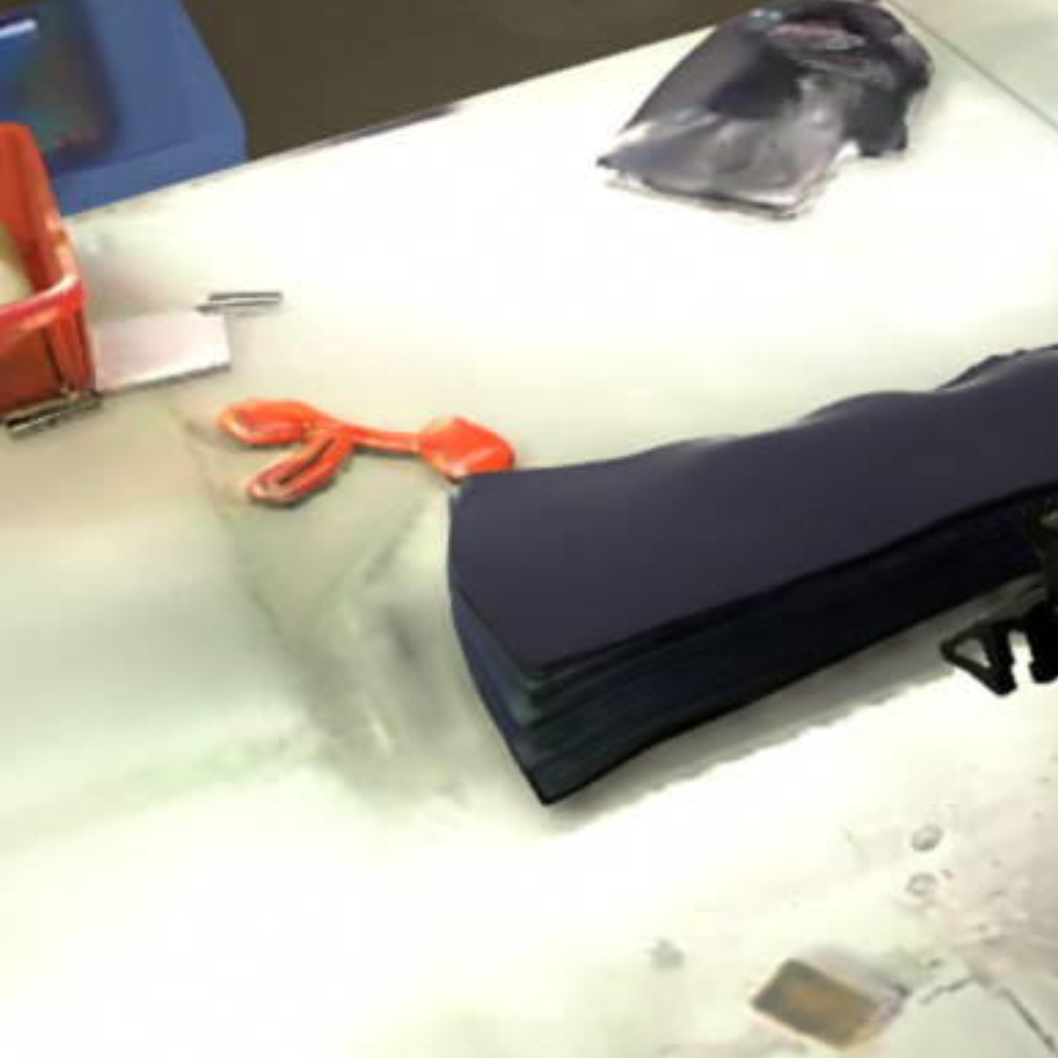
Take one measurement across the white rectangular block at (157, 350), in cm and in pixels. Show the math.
Real size ~ 16.3 cm
Endpoints: (93, 365), (226, 336)
Size in pixels = sqrt((226 - 93)**2 + (365 - 336)**2) = 136 px
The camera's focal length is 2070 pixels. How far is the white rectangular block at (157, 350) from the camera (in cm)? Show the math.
Depth = focal length * real size / size in pixels = 2070 * 16.3 / 136 = 248.1 cm
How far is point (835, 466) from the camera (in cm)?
200.7
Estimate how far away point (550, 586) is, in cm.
193.5
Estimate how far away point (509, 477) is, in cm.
215.9
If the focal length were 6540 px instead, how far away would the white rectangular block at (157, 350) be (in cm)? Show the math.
Depth = focal length * real size / size in pixels = 6540 * 16.3 / 136 = 783.8 cm
